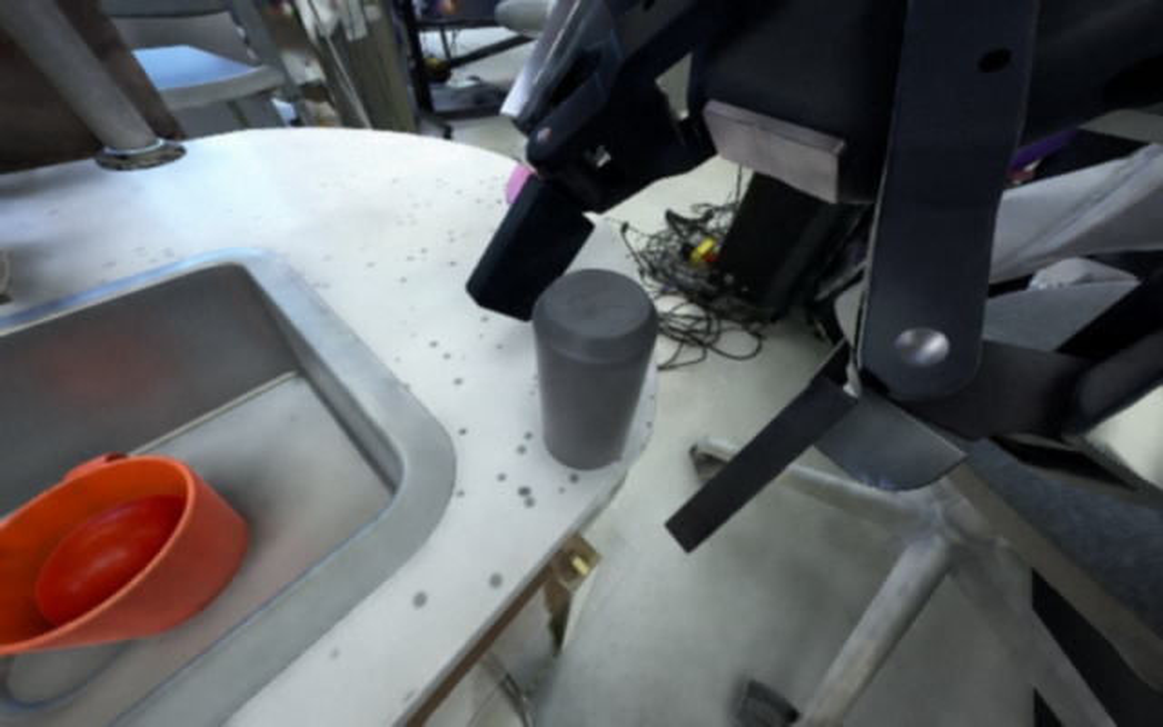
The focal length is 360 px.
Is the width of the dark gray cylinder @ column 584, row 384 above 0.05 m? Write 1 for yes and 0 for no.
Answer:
0
